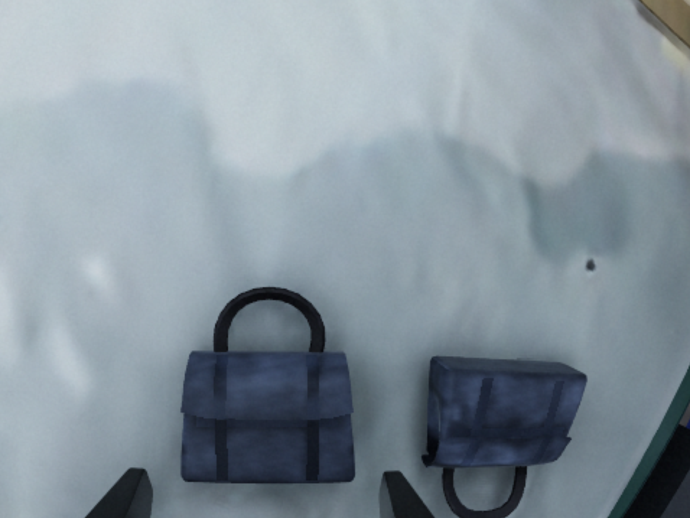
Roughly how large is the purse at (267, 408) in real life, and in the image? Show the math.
Actual span ≈ 5.0 cm
Endpoints: (267, 287), (267, 483)
Span in the image = 483 − 287 = 196 px
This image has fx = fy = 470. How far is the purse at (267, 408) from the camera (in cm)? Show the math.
Distance = focal length × actual span / span in the image = 470 × 5.0 / 196 = 12.0 cm
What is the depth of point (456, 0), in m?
0.113
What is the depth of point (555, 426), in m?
0.119
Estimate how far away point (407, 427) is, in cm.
13.4
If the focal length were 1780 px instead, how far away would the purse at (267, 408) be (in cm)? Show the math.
Distance = focal length × actual span / span in the image = 1780 × 5.0 / 196 = 45.4 cm
